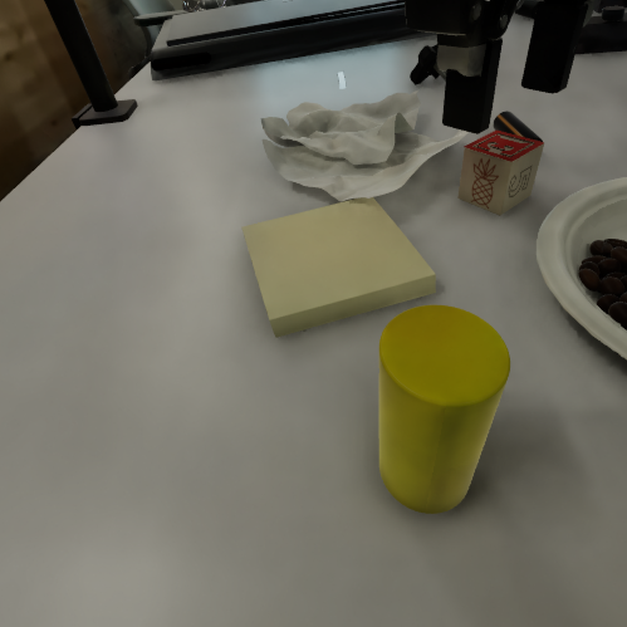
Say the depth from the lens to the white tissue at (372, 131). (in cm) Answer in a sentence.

Along the camera's viewing axis, the white tissue at (372, 131) is 29.1 centimetres out.

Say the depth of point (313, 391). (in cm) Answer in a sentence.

Along the camera's viewing axis, point (313, 391) is 16.3 centimetres out.

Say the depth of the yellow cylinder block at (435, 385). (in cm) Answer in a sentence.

Along the camera's viewing axis, the yellow cylinder block at (435, 385) is 8.8 centimetres out.

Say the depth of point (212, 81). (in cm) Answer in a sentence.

Along the camera's viewing axis, point (212, 81) is 48.7 centimetres out.

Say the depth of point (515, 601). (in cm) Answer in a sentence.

Along the camera's viewing axis, point (515, 601) is 10.9 centimetres out.

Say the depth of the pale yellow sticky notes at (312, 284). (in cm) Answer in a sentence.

Along the camera's viewing axis, the pale yellow sticky notes at (312, 284) are 19.0 centimetres out.

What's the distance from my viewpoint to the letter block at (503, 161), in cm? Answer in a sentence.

Looking through the camera, the letter block at (503, 161) is about 21.3 centimetres away.

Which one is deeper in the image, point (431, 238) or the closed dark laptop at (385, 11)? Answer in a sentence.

Measured from the camera, the farther of the closed dark laptop at (385, 11) and point (431, 238) is the closed dark laptop at (385, 11).

